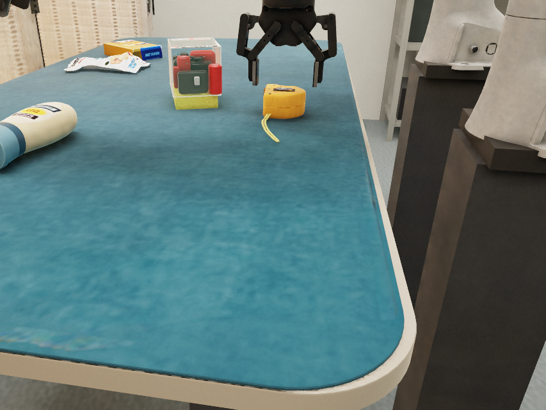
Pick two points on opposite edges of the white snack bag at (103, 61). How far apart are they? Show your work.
True span ≈ 17.8 cm
Opposite edges: (73, 60), (150, 63)
Span in the image = √((150 - 73)² + (63 - 60)²) = 77 px
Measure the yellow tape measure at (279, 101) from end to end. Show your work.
True span ≈ 6.7 cm
Opposite edges: (263, 100), (305, 103)
Span in the image = √((305 - 263)² + (103 - 100)²) = 42 px
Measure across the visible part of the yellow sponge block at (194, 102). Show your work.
True span ≈ 7.1 cm
Opposite edges: (174, 103), (217, 101)
Span in the image = √((217 - 174)² + (103 - 101)²) = 43 px
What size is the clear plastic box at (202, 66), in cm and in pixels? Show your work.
True span ≈ 9.1 cm
Opposite edges: (169, 68), (222, 66)
Span in the image = √((222 - 169)² + (68 - 66)²) = 53 px
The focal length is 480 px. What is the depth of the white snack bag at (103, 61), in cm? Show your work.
Distance = focal length · true span / span in the image = 480 · 17.8 / 77 = 111.0 cm
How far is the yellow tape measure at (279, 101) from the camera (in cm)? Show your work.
Distance = focal length · true span / span in the image = 480 · 6.7 / 42 = 76.6 cm
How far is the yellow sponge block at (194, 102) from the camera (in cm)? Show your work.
Distance = focal length · true span / span in the image = 480 · 7.1 / 43 = 79.3 cm
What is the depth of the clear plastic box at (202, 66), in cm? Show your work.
Distance = focal length · true span / span in the image = 480 · 9.1 / 53 = 82.4 cm
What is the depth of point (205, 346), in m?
0.30
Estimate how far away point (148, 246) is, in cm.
41.4
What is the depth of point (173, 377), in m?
0.29
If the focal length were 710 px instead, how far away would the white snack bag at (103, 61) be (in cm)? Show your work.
Distance = focal length · true span / span in the image = 710 · 17.8 / 77 = 164.1 cm
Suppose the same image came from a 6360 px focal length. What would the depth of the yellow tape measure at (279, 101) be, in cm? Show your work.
Distance = focal length · true span / span in the image = 6360 · 6.7 / 42 = 1014.6 cm
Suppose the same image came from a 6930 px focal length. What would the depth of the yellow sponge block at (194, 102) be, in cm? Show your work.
Distance = focal length · true span / span in the image = 6930 · 7.1 / 43 = 1144.3 cm
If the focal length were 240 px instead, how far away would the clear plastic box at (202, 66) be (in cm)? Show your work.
Distance = focal length · true span / span in the image = 240 · 9.1 / 53 = 41.2 cm
